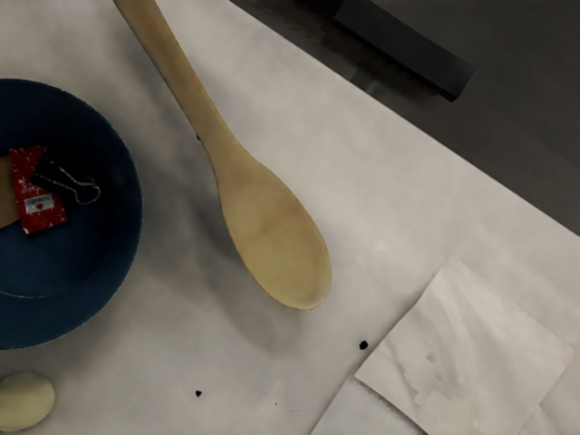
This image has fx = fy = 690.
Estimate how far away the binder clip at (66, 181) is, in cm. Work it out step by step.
Real span ≈ 3.0 cm
Edge pixels: (60, 196), (78, 158)
Span in the image = sqrt((78 - 60)^2 + (196 - 158)^2) = 42 px
Depth = focal length * real span / span in the image = 690 * 3.0 / 42 = 49.3 cm
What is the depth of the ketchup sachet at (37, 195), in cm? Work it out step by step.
Real span ≈ 6.0 cm
Edge pixels: (25, 147), (45, 227)
Span in the image = sqrt((45 - 25)^2 + (227 - 147)^2) = 82 px
Depth = focal length * real span / span in the image = 690 * 6.0 / 82 = 50.5 cm
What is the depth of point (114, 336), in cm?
50.7
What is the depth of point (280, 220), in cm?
46.5
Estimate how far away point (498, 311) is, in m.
0.529
